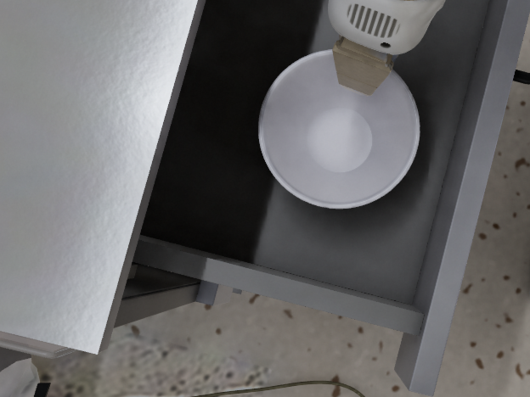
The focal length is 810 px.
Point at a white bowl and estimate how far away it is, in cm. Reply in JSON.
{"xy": [339, 152], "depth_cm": 70.6}
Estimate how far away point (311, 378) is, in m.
1.26
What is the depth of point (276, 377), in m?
1.26
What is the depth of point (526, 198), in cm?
129.6
